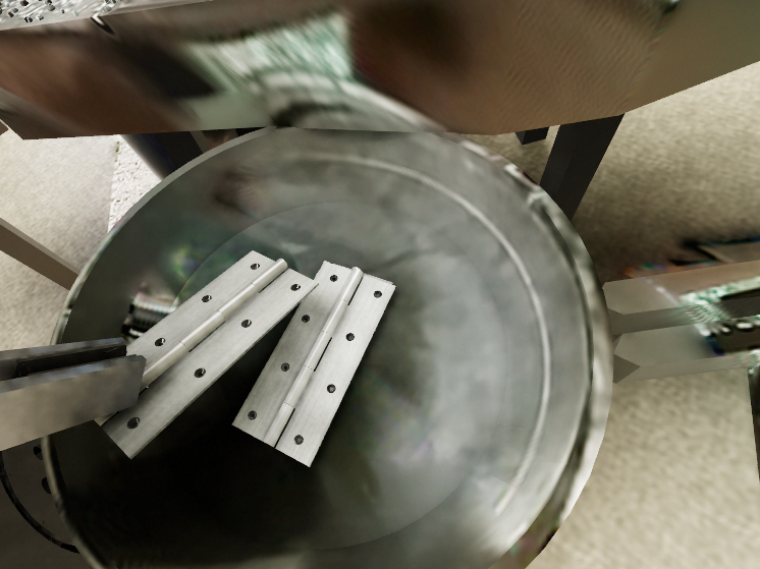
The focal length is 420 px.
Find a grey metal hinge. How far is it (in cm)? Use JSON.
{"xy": [162, 364], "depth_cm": 20.9}
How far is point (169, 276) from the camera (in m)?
0.32
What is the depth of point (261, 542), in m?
0.23
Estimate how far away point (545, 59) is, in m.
0.22
